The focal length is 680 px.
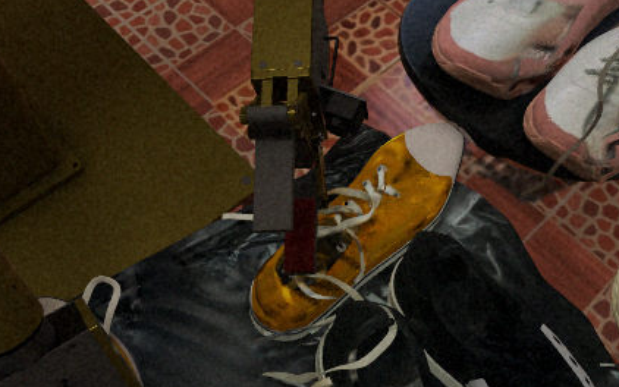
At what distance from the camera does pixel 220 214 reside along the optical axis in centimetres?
87.5

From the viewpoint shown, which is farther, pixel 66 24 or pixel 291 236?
pixel 66 24

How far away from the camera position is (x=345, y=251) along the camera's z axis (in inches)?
25.73

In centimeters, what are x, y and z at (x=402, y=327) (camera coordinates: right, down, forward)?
(8.0, 11.6, 58.1)

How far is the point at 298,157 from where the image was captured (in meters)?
0.49

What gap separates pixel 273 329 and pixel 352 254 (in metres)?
0.10

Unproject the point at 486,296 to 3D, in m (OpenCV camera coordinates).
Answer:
(0.172, 0.101, 0.651)

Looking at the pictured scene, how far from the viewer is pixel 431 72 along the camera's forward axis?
76.3 cm

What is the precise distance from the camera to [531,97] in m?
0.75

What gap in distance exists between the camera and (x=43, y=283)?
2.711ft

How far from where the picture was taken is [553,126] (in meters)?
0.65

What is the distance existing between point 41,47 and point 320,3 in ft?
2.04

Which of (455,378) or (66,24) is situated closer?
(455,378)

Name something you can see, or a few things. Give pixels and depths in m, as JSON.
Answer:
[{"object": "white shoelace", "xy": [106, 324], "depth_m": 0.615}]

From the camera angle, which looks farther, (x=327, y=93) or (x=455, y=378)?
(x=455, y=378)

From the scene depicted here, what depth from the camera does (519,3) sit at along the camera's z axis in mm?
724

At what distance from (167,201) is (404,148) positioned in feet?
1.06

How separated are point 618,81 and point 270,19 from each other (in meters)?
0.39
